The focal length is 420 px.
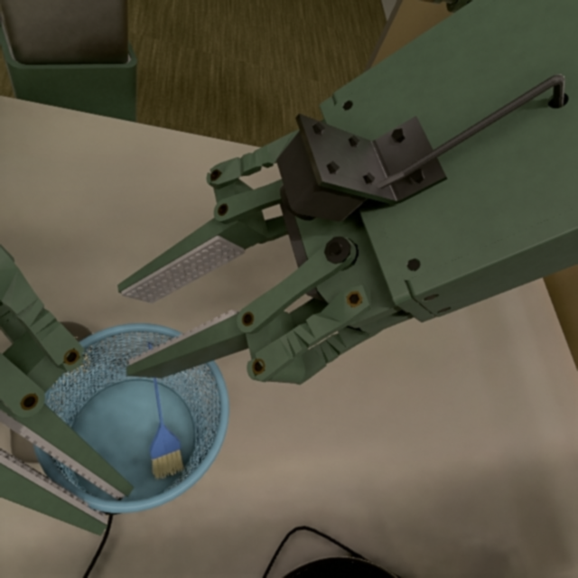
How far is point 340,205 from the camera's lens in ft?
0.457

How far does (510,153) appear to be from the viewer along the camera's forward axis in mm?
130

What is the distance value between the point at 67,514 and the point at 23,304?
3.62 inches

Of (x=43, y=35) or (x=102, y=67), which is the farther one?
(x=102, y=67)

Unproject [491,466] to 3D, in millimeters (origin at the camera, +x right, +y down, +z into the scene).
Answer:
(219, 191, 455)

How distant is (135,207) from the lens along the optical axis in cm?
45.9

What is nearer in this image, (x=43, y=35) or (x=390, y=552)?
(x=390, y=552)

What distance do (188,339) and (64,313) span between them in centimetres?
25.3

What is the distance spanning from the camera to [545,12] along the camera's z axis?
5.30 inches

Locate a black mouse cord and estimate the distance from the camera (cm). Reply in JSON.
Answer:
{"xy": [269, 565], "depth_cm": 34.5}

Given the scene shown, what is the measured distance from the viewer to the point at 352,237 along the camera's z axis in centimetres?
16.0

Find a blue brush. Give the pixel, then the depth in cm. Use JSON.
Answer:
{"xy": [171, 458], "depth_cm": 27.6}

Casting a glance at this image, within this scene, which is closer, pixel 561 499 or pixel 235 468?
pixel 235 468

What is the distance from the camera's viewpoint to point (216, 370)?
22.9cm

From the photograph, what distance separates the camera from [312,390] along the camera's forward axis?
429 millimetres

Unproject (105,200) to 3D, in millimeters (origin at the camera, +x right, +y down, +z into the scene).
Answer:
(-196, -94, 451)

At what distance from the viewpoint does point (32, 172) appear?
43.9 centimetres

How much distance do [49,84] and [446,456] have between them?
24.54 inches

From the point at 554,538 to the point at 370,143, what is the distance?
492 mm
